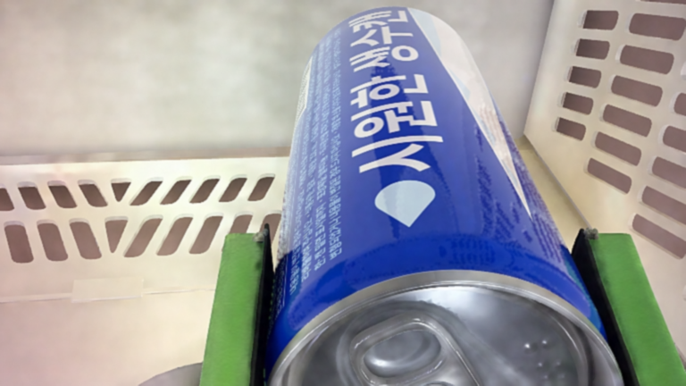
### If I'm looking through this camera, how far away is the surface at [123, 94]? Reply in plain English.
Looking through the camera, the surface at [123, 94] is about 0.302 metres away.

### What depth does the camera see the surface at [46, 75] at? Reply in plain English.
The distance between the lens and the surface at [46, 75] is 0.292 metres.

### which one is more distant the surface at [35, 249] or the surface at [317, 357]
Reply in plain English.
Of the surface at [35, 249] and the surface at [317, 357], the camera is farther from the surface at [35, 249].

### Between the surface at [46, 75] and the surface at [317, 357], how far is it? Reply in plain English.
The vector from the surface at [317, 357] to the surface at [46, 75] has a length of 0.231 metres.

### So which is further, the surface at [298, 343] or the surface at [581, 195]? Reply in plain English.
As for the surface at [298, 343] and the surface at [581, 195], the farther away is the surface at [581, 195].

